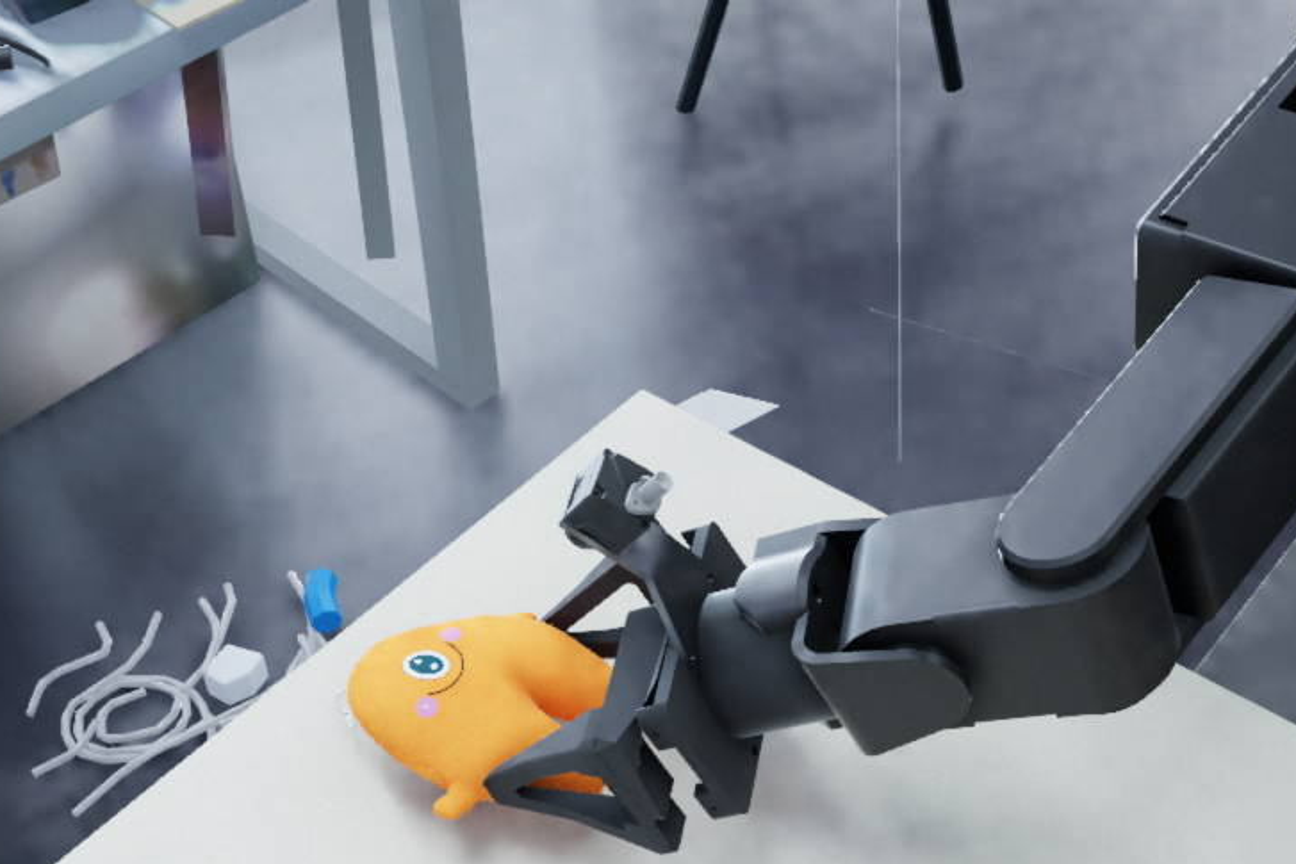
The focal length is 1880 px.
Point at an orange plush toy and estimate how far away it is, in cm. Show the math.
Pixel: (475, 708)
Opposite edges: (392, 756), (547, 624)
Span in the image = sqrt((547 - 392)^2 + (756 - 624)^2) = 204 px
Physical span ≈ 8.4 cm
Distance from the camera = focal length * physical span / span in the image = 1880 * 8.4 / 204 = 77.4 cm
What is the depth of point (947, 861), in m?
0.766
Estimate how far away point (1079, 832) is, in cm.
77.2
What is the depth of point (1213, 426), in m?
0.643
